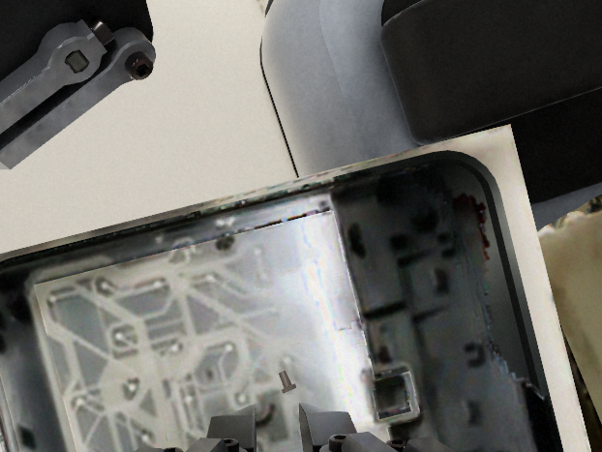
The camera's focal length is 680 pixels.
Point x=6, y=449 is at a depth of 24.2 cm.
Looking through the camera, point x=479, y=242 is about 25.6 cm away.
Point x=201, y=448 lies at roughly 14.2 cm from the camera.
